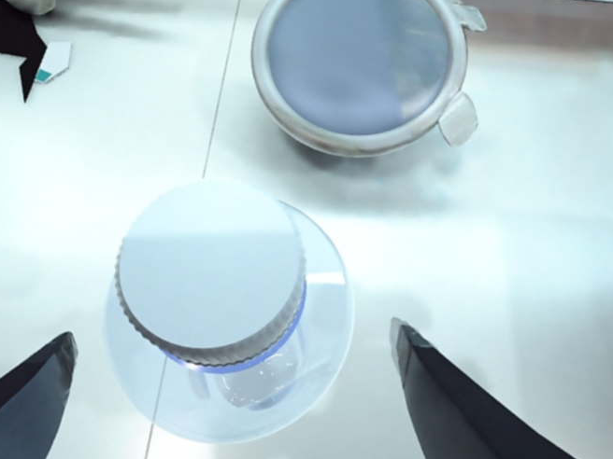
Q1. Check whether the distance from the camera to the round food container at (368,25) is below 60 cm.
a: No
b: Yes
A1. b: Yes

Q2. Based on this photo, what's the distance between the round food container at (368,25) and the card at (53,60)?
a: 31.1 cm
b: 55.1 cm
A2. a: 31.1 cm

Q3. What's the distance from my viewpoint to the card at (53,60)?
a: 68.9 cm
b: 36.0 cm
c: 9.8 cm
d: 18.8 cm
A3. b: 36.0 cm

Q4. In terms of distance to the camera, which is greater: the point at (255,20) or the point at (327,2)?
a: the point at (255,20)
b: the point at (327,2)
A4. a: the point at (255,20)

